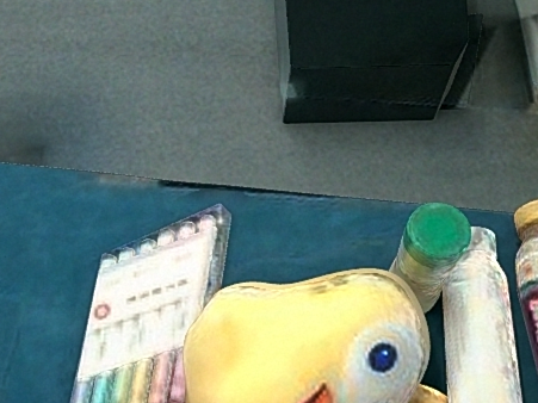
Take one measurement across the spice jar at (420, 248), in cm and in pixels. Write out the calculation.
Physical span: about 4.1 cm
Opposite edges: (402, 238), (454, 269)
Span in the image = sqrt((454 - 402)^2 + (269 - 238)^2) = 61 px
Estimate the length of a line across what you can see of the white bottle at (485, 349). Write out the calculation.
Physical span: about 4.6 cm
Opposite edges: (446, 353), (515, 347)
Span in the image = sqrt((515 - 446)^2 + (353 - 347)^2) = 69 px
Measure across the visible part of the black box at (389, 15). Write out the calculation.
Physical span: about 31.9 cm
Opposite edges: (275, 23), (467, 10)
Span in the image = sqrt((467 - 275)^2 + (23 - 10)^2) = 192 px
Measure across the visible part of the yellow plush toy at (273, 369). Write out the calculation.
Physical span: about 16.6 cm
Opposite edges: (185, 391), (427, 332)
Span in the image = sqrt((427 - 185)^2 + (391 - 332)^2) = 249 px
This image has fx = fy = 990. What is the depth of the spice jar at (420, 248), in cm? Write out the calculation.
Depth = focal length * physical span / span in the image = 990 * 4.1 / 61 = 66.5 cm
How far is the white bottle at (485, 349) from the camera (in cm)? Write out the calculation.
Depth = focal length * physical span / span in the image = 990 * 4.6 / 69 = 66.0 cm
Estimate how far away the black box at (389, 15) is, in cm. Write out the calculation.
Depth = focal length * physical span / span in the image = 990 * 31.9 / 192 = 164.5 cm
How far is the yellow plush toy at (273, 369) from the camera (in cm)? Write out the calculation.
Depth = focal length * physical span / span in the image = 990 * 16.6 / 249 = 66.0 cm
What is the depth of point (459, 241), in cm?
64.7
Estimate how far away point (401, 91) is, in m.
1.633
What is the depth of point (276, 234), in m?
0.766
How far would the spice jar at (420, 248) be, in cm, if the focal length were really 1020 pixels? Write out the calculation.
Depth = focal length * physical span / span in the image = 1020 * 4.1 / 61 = 68.6 cm
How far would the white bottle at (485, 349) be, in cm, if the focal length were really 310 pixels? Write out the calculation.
Depth = focal length * physical span / span in the image = 310 * 4.6 / 69 = 20.7 cm
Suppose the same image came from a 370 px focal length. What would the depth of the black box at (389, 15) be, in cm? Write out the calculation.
Depth = focal length * physical span / span in the image = 370 * 31.9 / 192 = 61.5 cm
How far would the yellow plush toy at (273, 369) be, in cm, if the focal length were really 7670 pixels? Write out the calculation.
Depth = focal length * physical span / span in the image = 7670 * 16.6 / 249 = 511.3 cm
